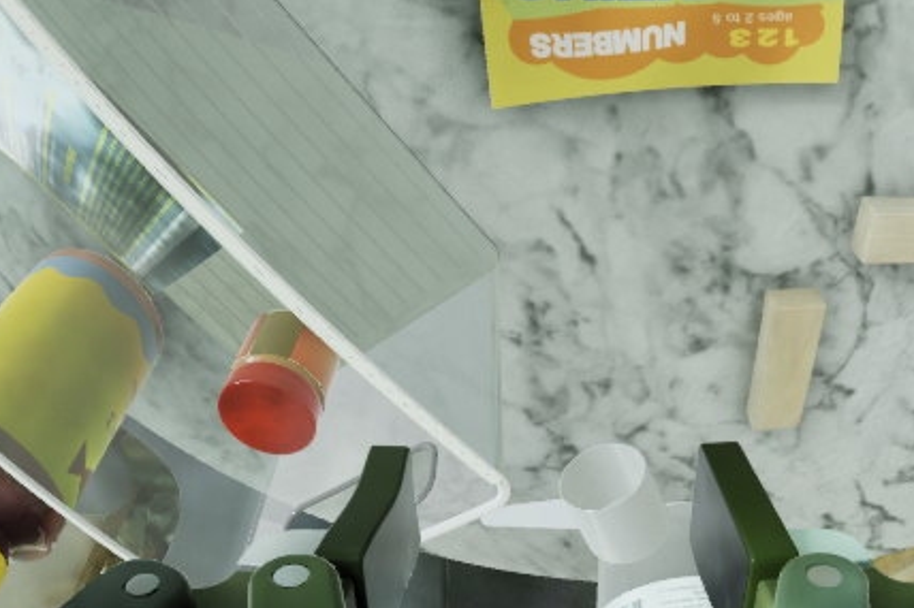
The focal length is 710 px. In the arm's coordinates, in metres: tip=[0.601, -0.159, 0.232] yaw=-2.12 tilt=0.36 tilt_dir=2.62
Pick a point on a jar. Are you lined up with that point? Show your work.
Jar: pixel (1, 504)
Spot straight below the gripper: (546, 140)
Gap right in the picture ≈ -0.196 m
Gap up in the picture ≈ -0.070 m
Picture right, in the arm's axes = (cos(yaw), sin(yaw)) = (cos(-2.12), sin(-2.12)) = (-0.522, -0.853)
Picture up, in the arm's axes = (-sin(yaw), cos(yaw)) = (0.853, -0.522)
Move = gap right × picture right + gap up × picture up = -0.196 × (-0.522, -0.853) + (-0.070) × (0.853, -0.522) = (0.043, 0.204) m
New position = tip + move = (0.601, -0.159) + (0.043, 0.204) = (0.644, 0.045) m
Length of the move = √(0.043² + 0.204²) = 0.208 m
Lined up (within 0.02 m)? 0.208 ≥ 0.02, so no
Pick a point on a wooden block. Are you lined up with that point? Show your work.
Wooden block: pixel (793, 361)
Spot straight below the gripper: (546, 140)
Gap right in the picture ≈ 0.113 m
Gap up in the picture ≈ -0.100 m
Picture right, in the arm's axes = (cos(yaw), sin(yaw)) = (cos(-2.12), sin(-2.12)) = (-0.522, -0.853)
Picture up, in the arm's axes = (-sin(yaw), cos(yaw)) = (0.853, -0.522)
Move = gap right × picture right + gap up × picture up = 0.113 × (-0.522, -0.853) + (-0.100) × (0.853, -0.522) = (-0.144, -0.044) m
New position = tip + move = (0.601, -0.159) + (-0.144, -0.044) = (0.457, -0.203) m
Length of the move = √((-0.144)² + (-0.044)²) = 0.151 m
Lined up (within 0.02 m)? 0.151 ≥ 0.02, so no
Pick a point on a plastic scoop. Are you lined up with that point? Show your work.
Plastic scoop: pixel (639, 515)
Spot straight below the gripper: (546, 140)
Gap right in the picture ≈ 0.044 m
Gap up in the picture ≈ -0.176 m
Picture right, in the arm's axes = (cos(yaw), sin(yaw)) = (cos(-2.12), sin(-2.12)) = (-0.522, -0.853)
Picture up, in the arm's axes = (-sin(yaw), cos(yaw)) = (0.853, -0.522)
Move = gap right × picture right + gap up × picture up = 0.044 × (-0.522, -0.853) + (-0.176) × (0.853, -0.522) = (-0.173, 0.054) m
New position = tip + move = (0.601, -0.159) + (-0.173, 0.054) = (0.428, -0.105) m
Length of the move = √((-0.173)² + 0.054²) = 0.181 m
Lined up (within 0.02 m)? 0.181 ≥ 0.02, so no
